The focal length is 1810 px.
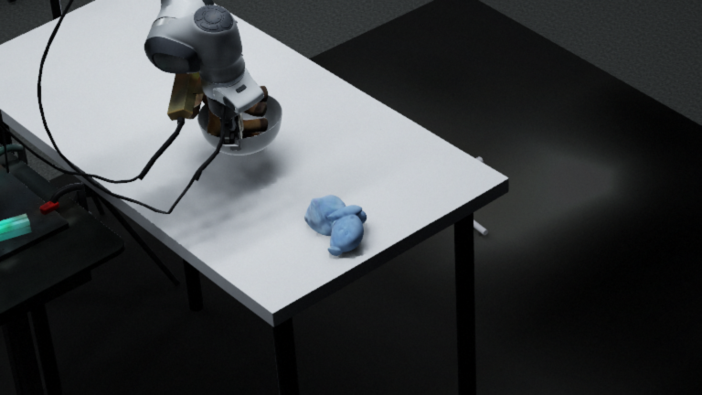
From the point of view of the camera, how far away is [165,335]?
477.2 cm

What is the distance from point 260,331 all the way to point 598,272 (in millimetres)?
922

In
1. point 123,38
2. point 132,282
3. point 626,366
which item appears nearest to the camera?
point 123,38

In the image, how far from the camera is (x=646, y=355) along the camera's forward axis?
460.9cm

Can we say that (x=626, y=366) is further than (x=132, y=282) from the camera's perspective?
No

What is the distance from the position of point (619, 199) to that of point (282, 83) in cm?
153.4

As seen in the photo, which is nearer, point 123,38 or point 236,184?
point 236,184

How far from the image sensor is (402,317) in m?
4.776

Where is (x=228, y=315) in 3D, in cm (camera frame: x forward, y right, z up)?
(482.0, -32.4, -31.4)

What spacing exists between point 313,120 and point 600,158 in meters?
1.696

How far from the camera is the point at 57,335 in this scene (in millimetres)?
4796

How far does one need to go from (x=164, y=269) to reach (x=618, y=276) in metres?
1.221

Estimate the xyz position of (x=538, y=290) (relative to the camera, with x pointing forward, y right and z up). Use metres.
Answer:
(4.835, 0.501, -0.247)

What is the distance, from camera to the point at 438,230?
138.86 inches

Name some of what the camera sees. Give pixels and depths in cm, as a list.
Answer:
- light blue plush toy (322, 211): 346.7 cm

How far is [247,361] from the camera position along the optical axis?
467.1 centimetres

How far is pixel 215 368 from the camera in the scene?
4.659 meters

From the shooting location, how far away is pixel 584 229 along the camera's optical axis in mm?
5034
